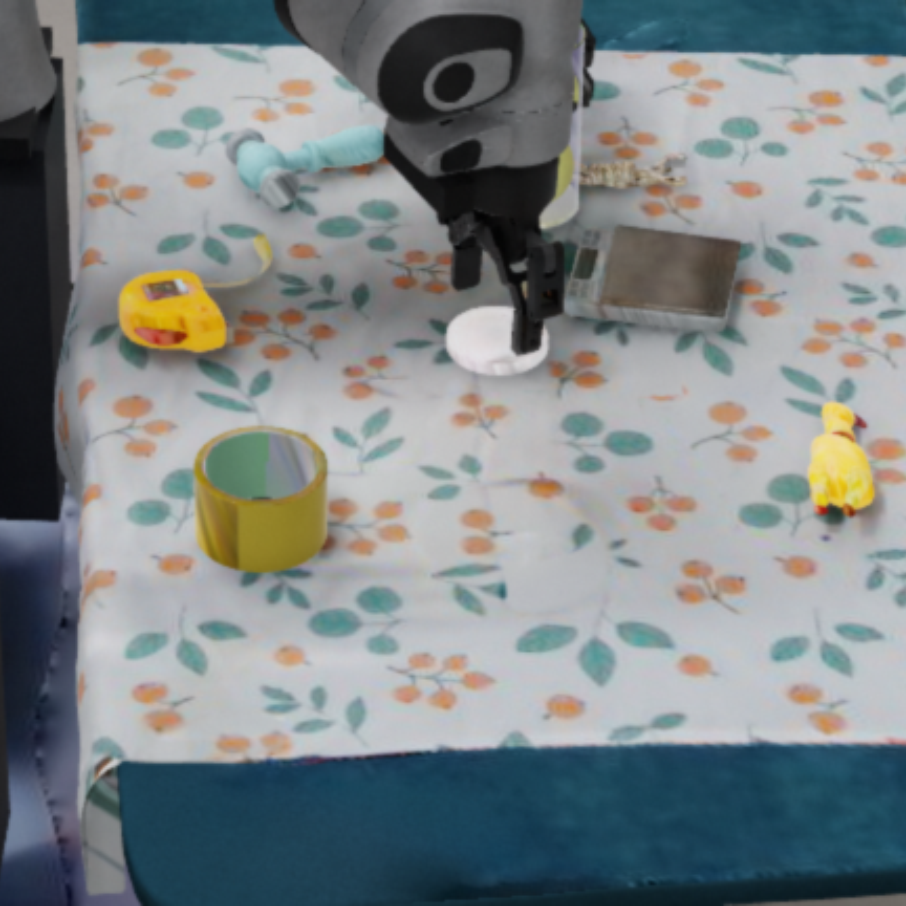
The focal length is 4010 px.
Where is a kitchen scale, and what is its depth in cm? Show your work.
Position in the image: (686, 296)
Opposite edges: (572, 267), (731, 287)
Size in pixels = √((731 - 572)² + (287 - 267)²) = 160 px
Real size ≈ 12.4 cm
Distance from the camera = focal length · real size / size in pixels = 4010 · 12.4 / 160 = 310.8 cm
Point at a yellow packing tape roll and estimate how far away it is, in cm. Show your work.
Position in the image: (250, 466)
Opposite edges: (195, 499), (326, 499)
Size in pixels = 326 - 195 = 131 px
Real size ≈ 9.0 cm
Distance from the camera = focal length · real size / size in pixels = 4010 · 9.0 / 131 = 275.5 cm
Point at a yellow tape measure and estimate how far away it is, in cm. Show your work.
Position in the image: (170, 296)
Opposite edges: (119, 304), (221, 314)
Size in pixels = √((221 - 119)² + (314 - 304)²) = 102 px
Real size ≈ 7.7 cm
Distance from the camera = focal length · real size / size in pixels = 4010 · 7.7 / 102 = 302.7 cm
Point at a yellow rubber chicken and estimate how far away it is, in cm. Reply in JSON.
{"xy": [835, 483], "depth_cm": 286.5}
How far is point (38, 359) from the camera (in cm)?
329.7
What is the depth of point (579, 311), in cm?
303.8
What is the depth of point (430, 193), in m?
2.84
